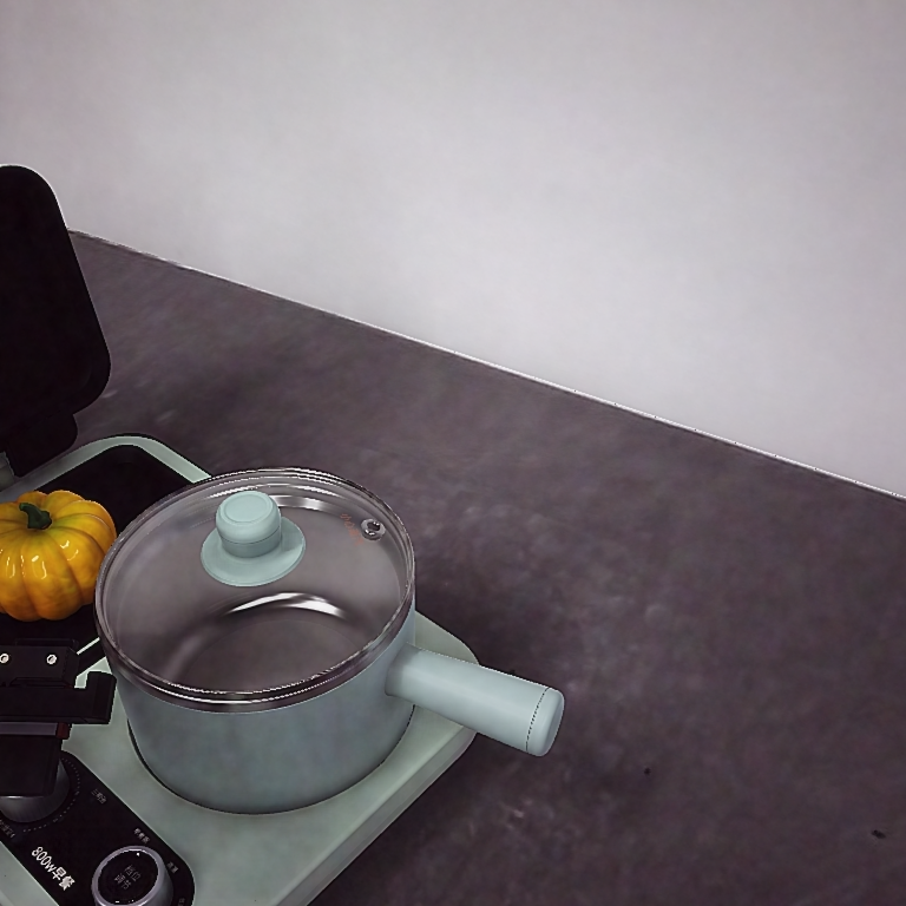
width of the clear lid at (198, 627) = 15.5 cm
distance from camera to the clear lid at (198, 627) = 50.1 cm
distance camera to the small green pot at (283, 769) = 51.9 cm
